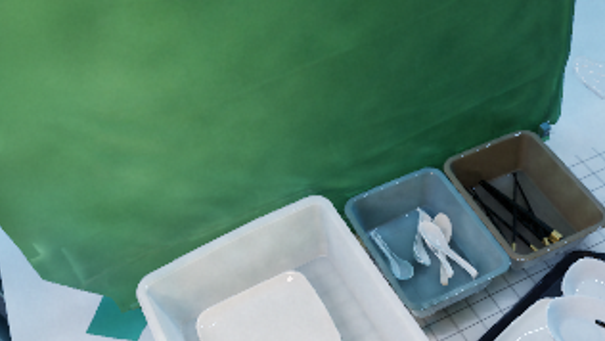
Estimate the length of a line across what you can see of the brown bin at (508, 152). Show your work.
Actual span ≈ 29.3 cm
Opposite edges: (490, 140), (566, 249)
Apparent span = √((566 − 490)² + (249 − 140)²) = 133 px
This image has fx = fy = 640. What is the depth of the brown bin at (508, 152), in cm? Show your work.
Depth = focal length × actual span / apparent span = 640 × 29.3 / 133 = 141.0 cm
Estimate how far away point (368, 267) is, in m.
1.16
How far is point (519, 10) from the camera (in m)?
1.21
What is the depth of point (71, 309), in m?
1.33
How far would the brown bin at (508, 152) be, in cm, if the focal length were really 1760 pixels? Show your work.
Depth = focal length × actual span / apparent span = 1760 × 29.3 / 133 = 387.7 cm
